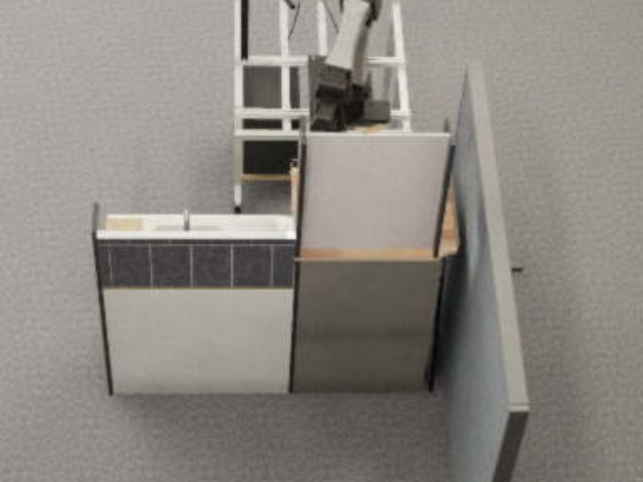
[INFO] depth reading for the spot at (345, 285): 13.1 ft.
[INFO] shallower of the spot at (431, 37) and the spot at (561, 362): The spot at (561, 362).
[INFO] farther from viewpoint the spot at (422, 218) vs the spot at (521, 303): The spot at (521, 303).
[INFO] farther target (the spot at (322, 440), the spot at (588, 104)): The spot at (588, 104).
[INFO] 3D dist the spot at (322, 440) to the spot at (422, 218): 2.5 ft.
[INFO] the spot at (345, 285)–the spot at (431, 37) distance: 5.0 ft.
